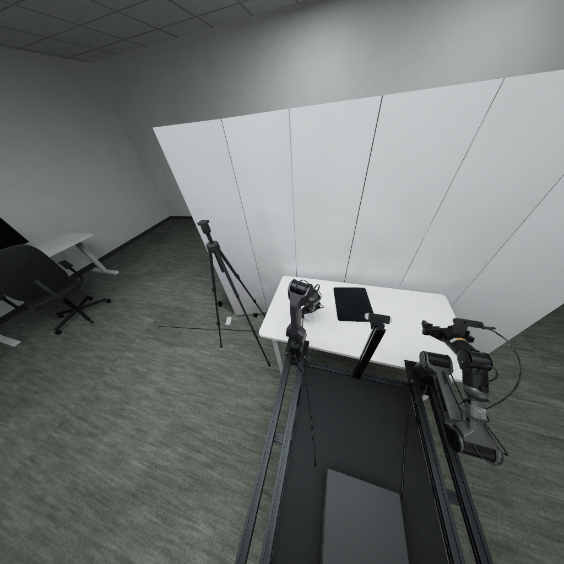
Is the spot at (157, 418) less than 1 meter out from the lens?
No
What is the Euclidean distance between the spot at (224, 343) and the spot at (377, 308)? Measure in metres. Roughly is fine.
1.6 meters
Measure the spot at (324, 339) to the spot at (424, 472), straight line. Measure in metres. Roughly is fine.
0.6 meters
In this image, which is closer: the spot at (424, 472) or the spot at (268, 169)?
The spot at (424, 472)
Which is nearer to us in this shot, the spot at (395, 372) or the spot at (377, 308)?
The spot at (377, 308)
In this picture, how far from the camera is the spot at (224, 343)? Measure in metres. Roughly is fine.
2.0 meters
